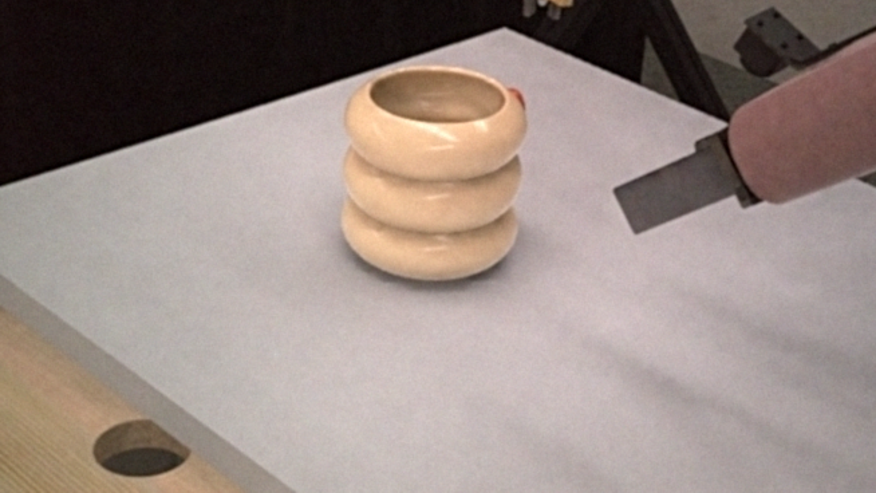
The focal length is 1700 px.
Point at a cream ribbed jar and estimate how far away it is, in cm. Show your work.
Location: (410, 208)
Edges: (343, 170), (522, 175)
Size in pixels = √((522 - 343)² + (175 - 170)²) = 179 px
Real size ≈ 10.3 cm
Depth = focal length · real size / size in pixels = 1700 · 10.3 / 179 = 97.8 cm
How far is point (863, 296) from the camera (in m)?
1.002
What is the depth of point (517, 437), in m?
0.847
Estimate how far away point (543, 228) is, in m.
1.048
